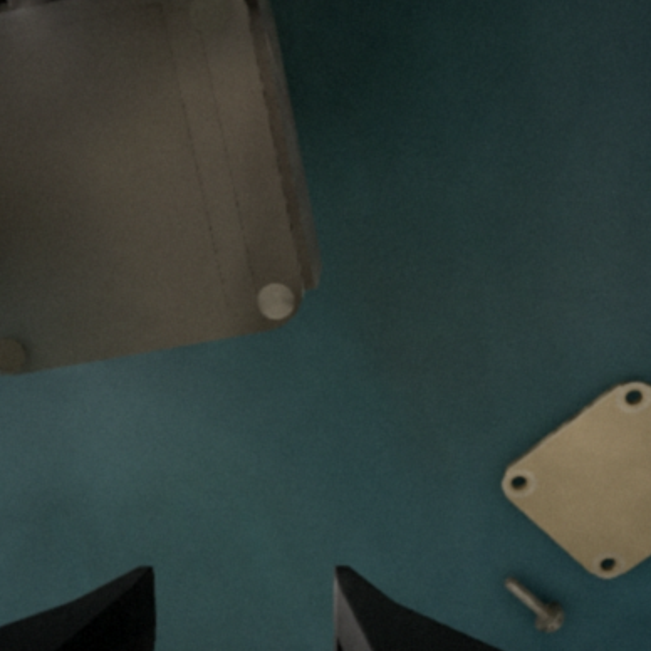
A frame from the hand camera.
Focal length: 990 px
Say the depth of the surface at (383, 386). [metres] Approximately 0.371 m.
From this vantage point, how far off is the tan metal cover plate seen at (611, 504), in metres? Approximately 0.389 m.
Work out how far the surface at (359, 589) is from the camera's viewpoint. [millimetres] Approximately 160 mm.
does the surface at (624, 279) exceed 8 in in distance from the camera Yes.
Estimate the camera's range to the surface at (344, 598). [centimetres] Approximately 15.5 cm.
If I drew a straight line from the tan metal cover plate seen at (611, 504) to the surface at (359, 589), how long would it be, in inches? Approximately 10.0 in.
